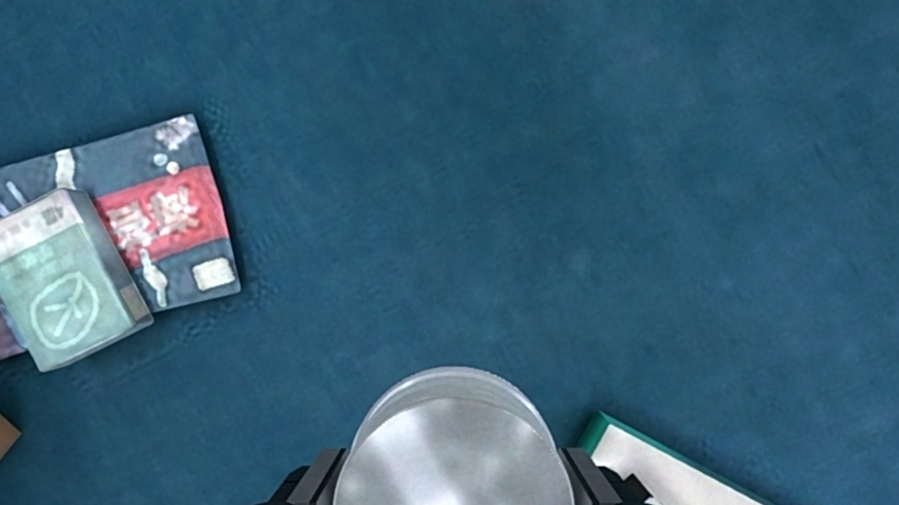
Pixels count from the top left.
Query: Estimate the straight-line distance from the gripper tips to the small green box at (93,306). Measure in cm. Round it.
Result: ~22 centimeters
